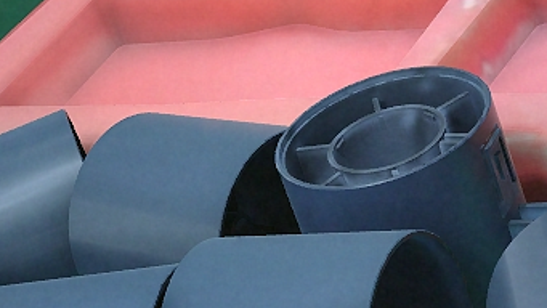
Please estimate how far the point at (137, 58) lies from the point at (161, 188). (Unit: centimetres) Roughly is fine. Just the number.

16

Of the two, the point at (170, 31) and the point at (161, 188), which one is farther back?

point at (170, 31)

From the camera, how far is the point at (465, 109) in centimetres? Roughly is fine. Just the number.

54

